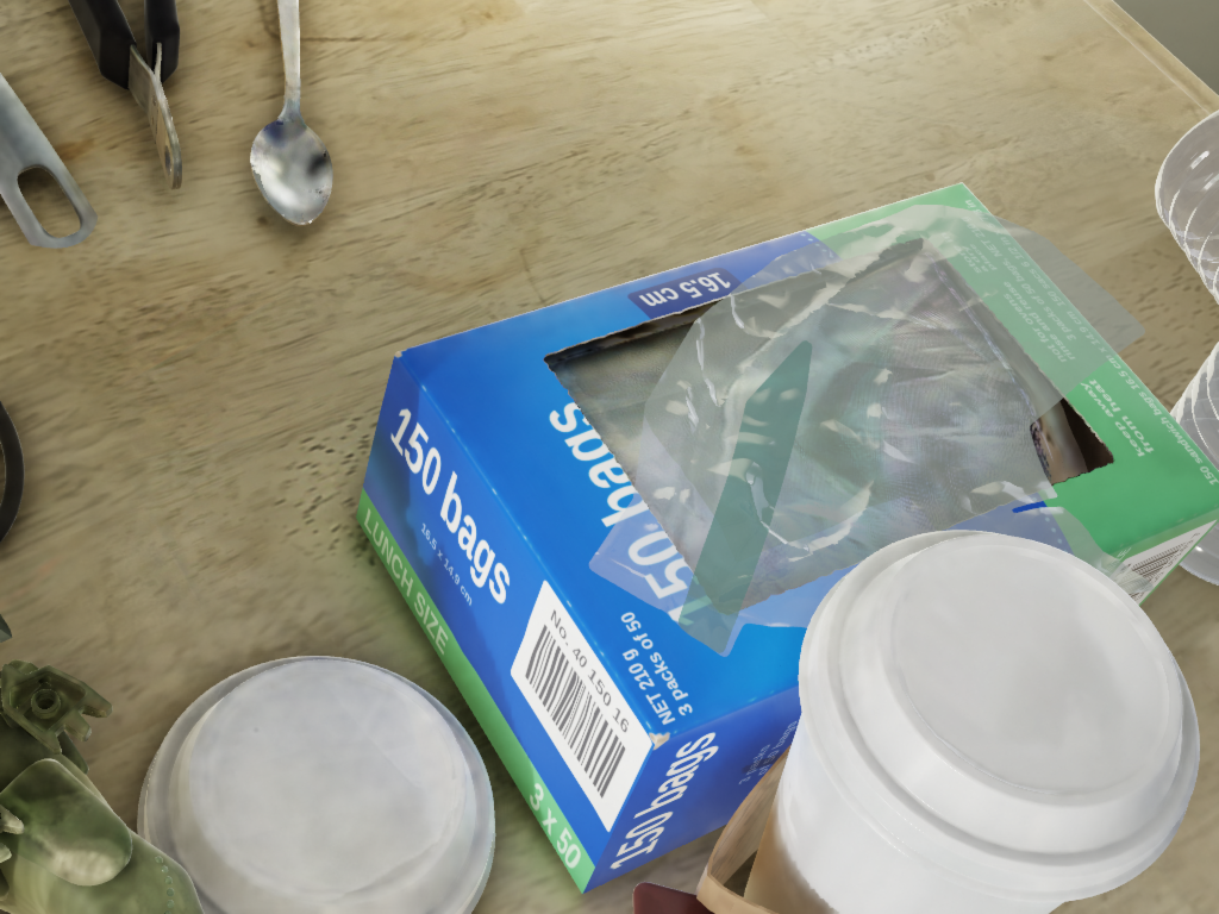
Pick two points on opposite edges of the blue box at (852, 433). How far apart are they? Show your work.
Actual size ≈ 21.0 cm
Edges: (437, 654), (1112, 296)
Size in the image = √((1112 - 437)² + (654 - 296)²) = 764 px
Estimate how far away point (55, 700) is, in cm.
47.1
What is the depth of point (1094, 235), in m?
0.75
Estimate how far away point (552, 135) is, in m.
0.72
